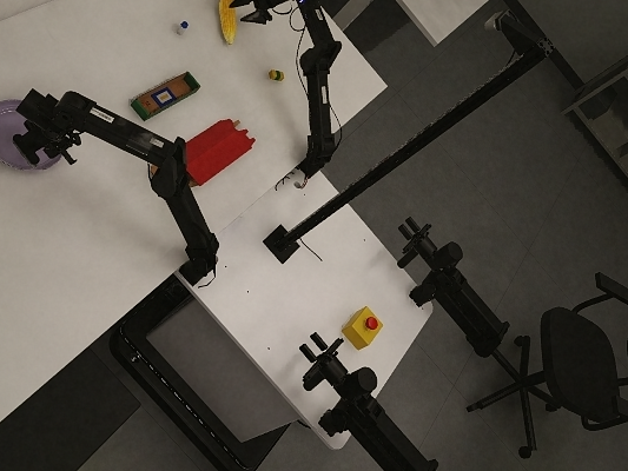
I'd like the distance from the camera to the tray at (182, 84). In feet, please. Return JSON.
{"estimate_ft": 7}
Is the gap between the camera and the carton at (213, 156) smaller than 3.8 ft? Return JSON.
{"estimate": false}
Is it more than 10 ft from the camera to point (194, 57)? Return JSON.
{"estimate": false}
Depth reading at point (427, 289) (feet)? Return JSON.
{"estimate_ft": 7}
